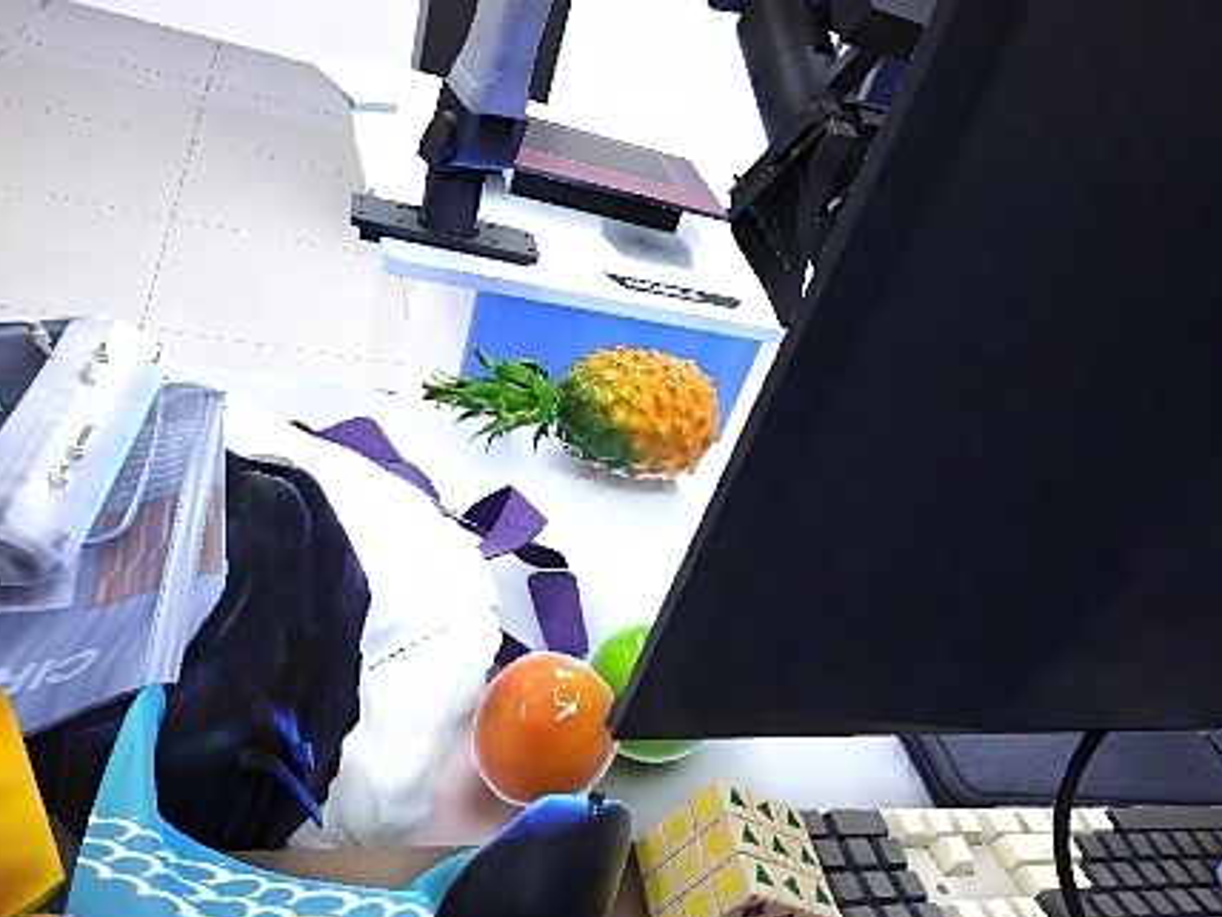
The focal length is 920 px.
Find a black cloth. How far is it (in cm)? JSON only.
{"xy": [292, 704], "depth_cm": 39.3}
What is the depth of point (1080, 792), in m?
0.575
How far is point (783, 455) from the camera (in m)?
0.242
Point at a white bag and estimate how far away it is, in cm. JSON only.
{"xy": [404, 712], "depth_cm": 41.4}
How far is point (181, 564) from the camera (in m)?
0.447
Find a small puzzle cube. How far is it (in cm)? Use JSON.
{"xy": [740, 895], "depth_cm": 37.5}
